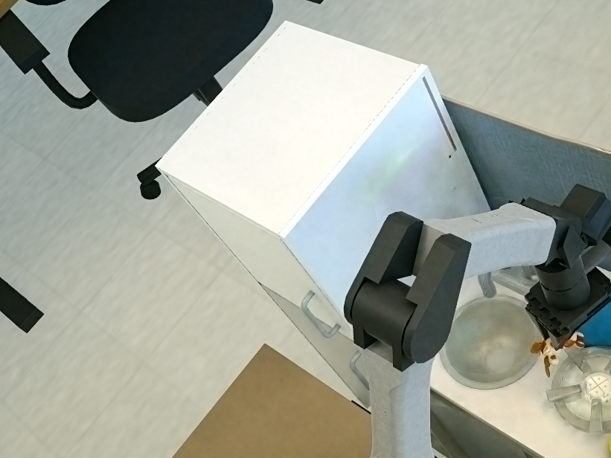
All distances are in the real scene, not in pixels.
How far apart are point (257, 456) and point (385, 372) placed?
479 millimetres

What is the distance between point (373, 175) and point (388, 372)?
400 millimetres

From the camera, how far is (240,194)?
1240 mm

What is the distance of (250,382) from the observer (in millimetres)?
1403

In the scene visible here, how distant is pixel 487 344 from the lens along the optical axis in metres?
1.442

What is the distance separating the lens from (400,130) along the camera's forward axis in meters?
1.243

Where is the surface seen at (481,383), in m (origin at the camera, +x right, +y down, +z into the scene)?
(0.263, 0.230, 1.344)

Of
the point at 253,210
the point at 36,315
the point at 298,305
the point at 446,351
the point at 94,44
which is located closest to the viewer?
the point at 253,210

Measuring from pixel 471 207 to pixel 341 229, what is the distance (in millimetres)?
301

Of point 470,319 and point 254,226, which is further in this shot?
point 470,319

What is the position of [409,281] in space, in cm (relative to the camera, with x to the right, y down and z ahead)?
(16.1, 8.1, 139.7)

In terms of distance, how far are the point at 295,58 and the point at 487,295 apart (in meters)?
0.451

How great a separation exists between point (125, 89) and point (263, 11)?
0.373 m

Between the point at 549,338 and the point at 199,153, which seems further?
the point at 199,153

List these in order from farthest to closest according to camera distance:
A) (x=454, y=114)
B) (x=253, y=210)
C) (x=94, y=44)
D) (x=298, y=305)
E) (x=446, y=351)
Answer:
1. (x=94, y=44)
2. (x=298, y=305)
3. (x=446, y=351)
4. (x=454, y=114)
5. (x=253, y=210)

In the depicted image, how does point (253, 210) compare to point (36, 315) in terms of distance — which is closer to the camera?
point (253, 210)

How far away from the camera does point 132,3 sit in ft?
7.759

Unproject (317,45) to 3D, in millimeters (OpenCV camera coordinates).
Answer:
(18, -271, 1352)

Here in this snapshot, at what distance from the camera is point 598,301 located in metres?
1.143

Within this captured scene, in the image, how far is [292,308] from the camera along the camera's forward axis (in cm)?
156.1

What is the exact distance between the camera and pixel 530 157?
1.251 m

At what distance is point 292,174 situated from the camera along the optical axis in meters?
1.221

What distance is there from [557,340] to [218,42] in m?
1.234
